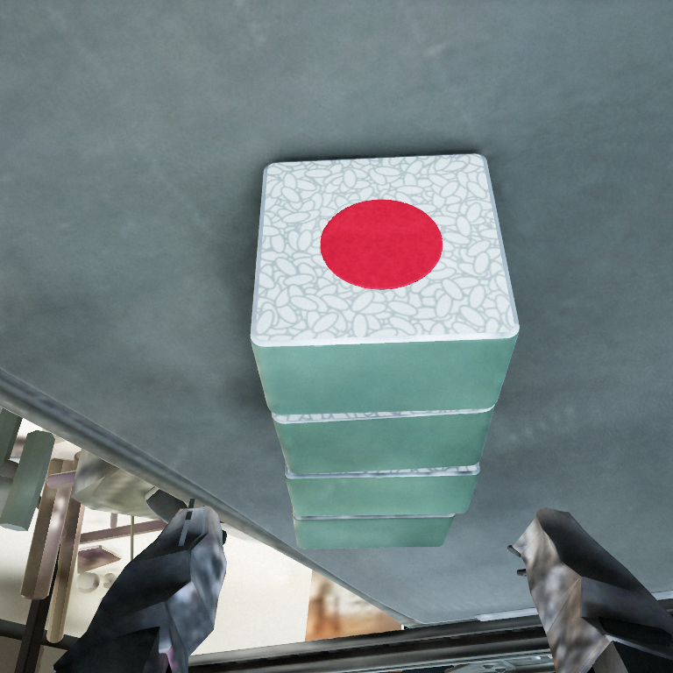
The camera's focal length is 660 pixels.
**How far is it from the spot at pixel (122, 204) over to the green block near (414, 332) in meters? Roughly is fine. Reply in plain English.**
A string stretched from the spot at pixel (122, 204) to the green block near (414, 332) would measure 0.06 m.

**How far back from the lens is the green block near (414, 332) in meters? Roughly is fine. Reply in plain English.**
In camera coordinates, the green block near (414, 332) has a depth of 0.09 m.

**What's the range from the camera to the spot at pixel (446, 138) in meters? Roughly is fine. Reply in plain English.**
From where the picture was taken, the spot at pixel (446, 138) is about 0.11 m away.

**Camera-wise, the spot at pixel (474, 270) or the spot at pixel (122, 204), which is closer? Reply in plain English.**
Comparing the spot at pixel (474, 270) with the spot at pixel (122, 204), the nearer to the camera is the spot at pixel (474, 270).

